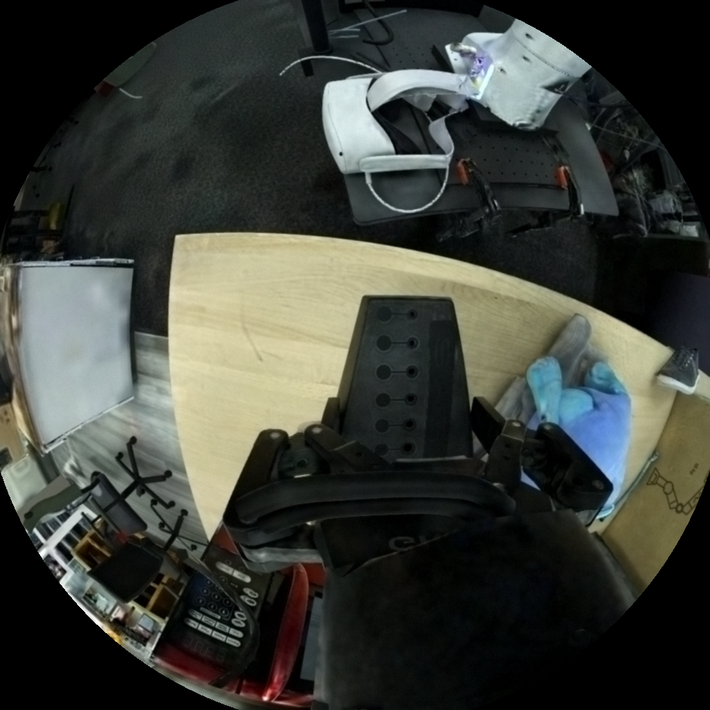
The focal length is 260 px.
Q: What's the camera depth reading for the spot at <226, 135>? I need it in inches.
A: 34.8
Q: What's the z-distance of the headset near <348, 131> from the camera? I need it in inches.
A: 8.9
Q: How far away does the spot at <362, 263> sit from the point where this was shot? I need it in inches.
A: 9.5
